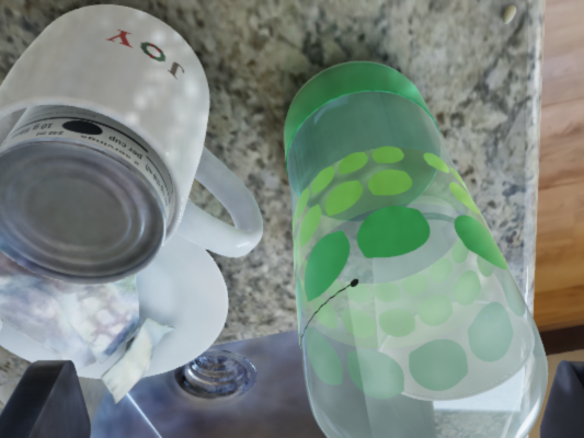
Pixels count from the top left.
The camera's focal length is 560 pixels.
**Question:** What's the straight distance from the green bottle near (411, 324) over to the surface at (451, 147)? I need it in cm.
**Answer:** 21.5 cm or so.

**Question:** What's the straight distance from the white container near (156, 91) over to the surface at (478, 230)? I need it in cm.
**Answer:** 14.3 cm or so.

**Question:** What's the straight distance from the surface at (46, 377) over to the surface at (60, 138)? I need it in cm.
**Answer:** 13.4 cm or so.

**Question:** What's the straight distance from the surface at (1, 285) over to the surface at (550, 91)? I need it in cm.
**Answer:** 126.8 cm or so.

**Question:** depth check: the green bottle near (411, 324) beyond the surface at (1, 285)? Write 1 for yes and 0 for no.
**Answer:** 0

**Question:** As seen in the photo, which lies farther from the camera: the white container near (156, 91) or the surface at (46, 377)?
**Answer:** The more distant is the white container near (156, 91).

